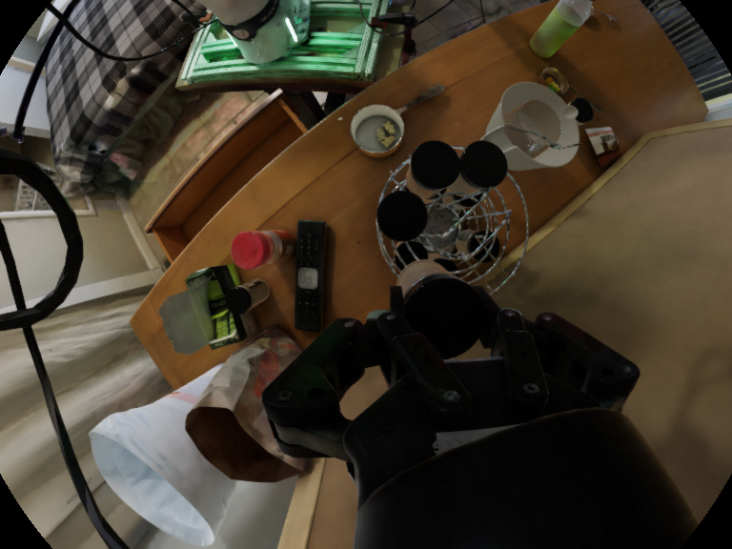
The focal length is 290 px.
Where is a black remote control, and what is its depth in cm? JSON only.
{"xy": [313, 316], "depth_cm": 48.4}
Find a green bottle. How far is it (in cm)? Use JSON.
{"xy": [555, 34], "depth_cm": 30.6}
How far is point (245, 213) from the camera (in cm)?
49.1
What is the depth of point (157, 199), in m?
1.425
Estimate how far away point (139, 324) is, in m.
0.559
